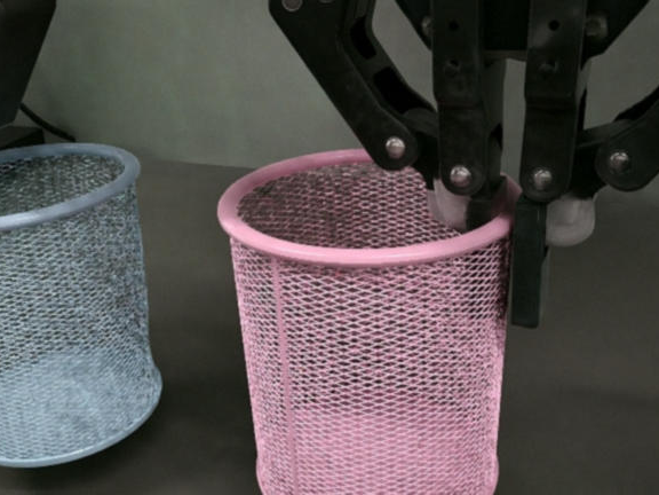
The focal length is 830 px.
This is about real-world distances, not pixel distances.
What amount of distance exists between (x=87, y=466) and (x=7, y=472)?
33 millimetres

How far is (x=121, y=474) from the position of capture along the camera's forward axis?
334mm

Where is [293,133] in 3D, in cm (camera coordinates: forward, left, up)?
(64.8, 2.8, 8.9)

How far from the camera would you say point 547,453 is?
0.334 metres

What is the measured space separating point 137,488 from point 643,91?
401 millimetres

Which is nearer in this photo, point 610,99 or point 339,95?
point 339,95

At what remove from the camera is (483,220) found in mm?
223

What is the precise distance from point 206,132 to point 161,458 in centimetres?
38.4

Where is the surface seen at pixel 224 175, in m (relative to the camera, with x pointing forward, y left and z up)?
(0.642, 0.081, 0.056)

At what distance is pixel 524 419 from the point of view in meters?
0.354

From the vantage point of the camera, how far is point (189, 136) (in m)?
0.687

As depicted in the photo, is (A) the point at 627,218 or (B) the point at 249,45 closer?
(A) the point at 627,218

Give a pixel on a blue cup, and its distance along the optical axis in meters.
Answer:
(56,417), 0.327 meters

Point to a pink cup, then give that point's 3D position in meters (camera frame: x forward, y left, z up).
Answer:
[411,446], at (0.290, -0.029, -0.069)

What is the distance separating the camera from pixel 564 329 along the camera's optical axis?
0.417 meters

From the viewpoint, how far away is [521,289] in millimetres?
226

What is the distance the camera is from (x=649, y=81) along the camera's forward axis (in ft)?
1.755

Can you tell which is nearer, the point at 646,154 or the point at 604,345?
the point at 646,154

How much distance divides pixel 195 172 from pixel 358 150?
387mm
